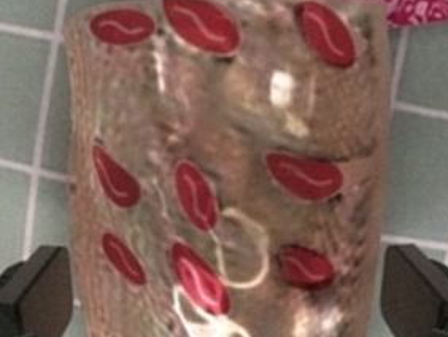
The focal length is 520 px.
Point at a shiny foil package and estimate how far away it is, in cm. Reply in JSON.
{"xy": [188, 154], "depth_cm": 13.4}
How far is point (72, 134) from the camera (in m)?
0.156
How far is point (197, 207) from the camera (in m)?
0.132
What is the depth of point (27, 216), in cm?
17.6
